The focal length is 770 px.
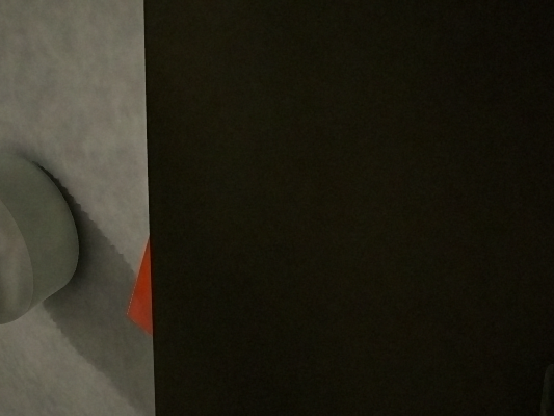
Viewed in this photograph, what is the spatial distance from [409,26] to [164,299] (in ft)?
0.355

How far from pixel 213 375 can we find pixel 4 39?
0.693 feet

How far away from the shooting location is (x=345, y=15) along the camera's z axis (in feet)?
0.500

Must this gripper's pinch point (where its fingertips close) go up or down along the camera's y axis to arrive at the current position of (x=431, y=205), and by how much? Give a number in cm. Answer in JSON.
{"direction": "up", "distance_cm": 2.9}

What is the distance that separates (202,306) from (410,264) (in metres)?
0.067

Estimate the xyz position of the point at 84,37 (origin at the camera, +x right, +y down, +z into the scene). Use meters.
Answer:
(-0.081, -0.071, 0.320)

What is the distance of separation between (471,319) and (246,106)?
6.8 centimetres

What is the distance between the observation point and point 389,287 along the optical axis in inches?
6.71

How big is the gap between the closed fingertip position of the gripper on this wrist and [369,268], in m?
0.046

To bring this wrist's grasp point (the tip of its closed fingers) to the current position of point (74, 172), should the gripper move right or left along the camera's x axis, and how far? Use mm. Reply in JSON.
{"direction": "left", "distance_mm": 92}

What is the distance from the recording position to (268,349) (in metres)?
0.199

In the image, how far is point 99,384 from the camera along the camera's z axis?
40.8 centimetres

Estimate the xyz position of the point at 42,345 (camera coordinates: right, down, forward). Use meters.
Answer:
(-0.132, 0.077, 0.426)

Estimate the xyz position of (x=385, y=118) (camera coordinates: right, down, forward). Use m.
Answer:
(0.022, -0.018, 0.156)

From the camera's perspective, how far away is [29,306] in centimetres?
35.6

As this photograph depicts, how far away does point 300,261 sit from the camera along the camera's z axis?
7.17 inches

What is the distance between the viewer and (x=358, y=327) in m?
0.180

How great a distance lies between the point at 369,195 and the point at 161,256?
0.070 m

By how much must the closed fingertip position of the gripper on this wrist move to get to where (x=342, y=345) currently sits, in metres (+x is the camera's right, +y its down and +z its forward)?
(0.018, 0.005, 0.050)

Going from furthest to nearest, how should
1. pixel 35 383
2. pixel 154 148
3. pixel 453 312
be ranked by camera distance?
1. pixel 35 383
2. pixel 154 148
3. pixel 453 312

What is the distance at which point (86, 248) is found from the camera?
371mm

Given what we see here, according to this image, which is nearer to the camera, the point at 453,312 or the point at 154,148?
the point at 453,312

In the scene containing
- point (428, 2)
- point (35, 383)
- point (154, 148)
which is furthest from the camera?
point (35, 383)

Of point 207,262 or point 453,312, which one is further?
point 207,262

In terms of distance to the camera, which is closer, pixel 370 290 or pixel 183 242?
pixel 370 290

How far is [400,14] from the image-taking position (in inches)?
5.75

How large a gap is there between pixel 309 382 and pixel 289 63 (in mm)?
82
